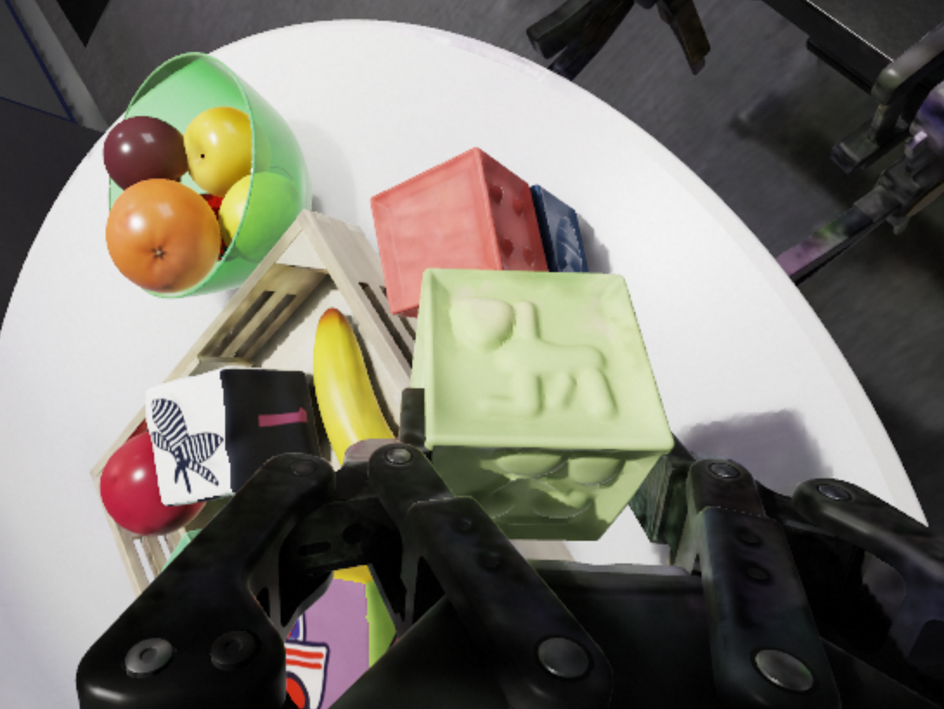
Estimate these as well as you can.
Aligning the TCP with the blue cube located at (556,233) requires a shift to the right.
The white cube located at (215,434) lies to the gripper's left.
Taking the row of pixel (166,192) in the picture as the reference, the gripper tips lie below it.
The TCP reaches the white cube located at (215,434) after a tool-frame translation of 144 millimeters to the left, 91 millimeters down and 163 millimeters forward.
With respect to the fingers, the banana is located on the left.
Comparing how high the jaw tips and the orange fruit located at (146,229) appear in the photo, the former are lower.
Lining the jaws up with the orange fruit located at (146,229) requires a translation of 187 millimeters to the left and 22 millimeters up.
